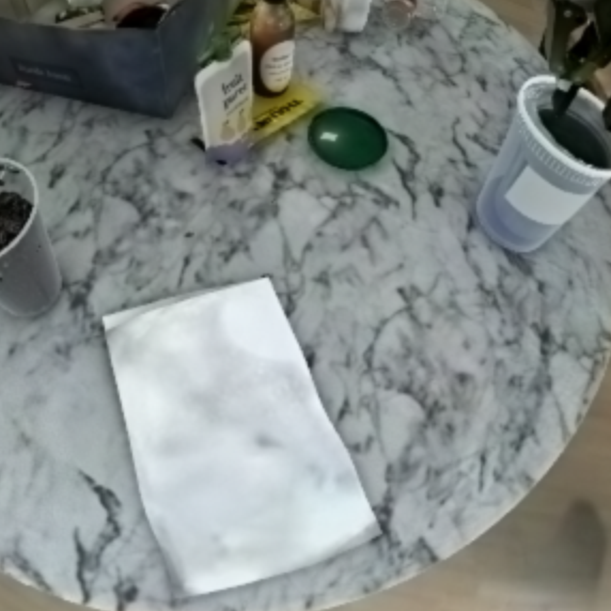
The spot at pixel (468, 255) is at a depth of 45.0 cm.
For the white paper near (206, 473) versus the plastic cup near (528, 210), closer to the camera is the white paper.
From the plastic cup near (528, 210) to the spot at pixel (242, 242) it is 25.9 cm.
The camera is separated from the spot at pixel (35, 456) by 31.9 cm.
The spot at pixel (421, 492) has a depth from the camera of 35.6 cm.
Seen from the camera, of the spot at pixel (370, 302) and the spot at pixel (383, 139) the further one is the spot at pixel (383, 139).
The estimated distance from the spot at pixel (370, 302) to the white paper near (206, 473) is 19.3 cm.
